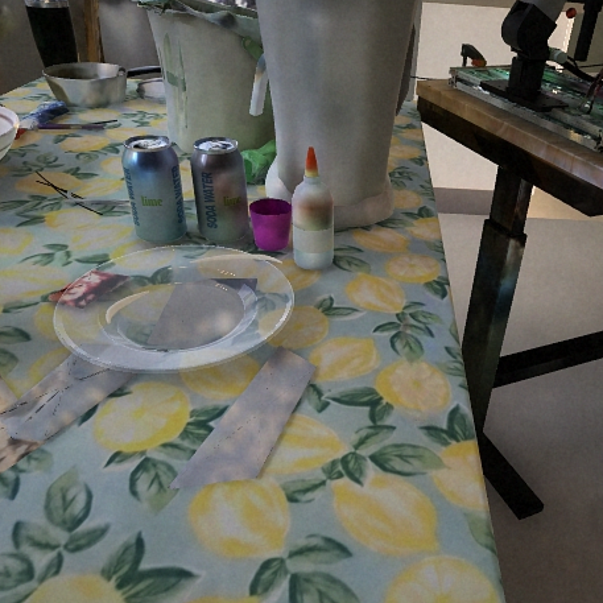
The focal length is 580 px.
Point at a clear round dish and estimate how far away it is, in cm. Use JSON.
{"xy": [184, 302], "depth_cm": 63.1}
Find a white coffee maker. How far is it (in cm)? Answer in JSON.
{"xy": [325, 13], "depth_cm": 64.3}
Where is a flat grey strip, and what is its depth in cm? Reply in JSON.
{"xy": [79, 387], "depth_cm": 50.8}
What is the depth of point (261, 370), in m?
0.549
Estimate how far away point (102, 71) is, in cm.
128.8
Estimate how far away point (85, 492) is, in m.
0.424
